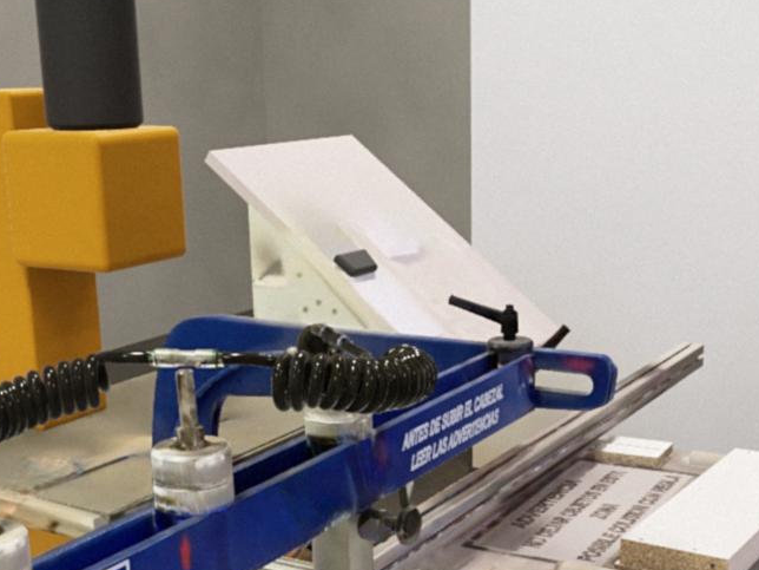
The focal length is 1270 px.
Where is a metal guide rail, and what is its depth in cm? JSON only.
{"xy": [451, 502], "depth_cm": 152.3}
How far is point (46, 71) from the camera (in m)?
1.913
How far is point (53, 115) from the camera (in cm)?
192.5
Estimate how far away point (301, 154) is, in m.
1.661
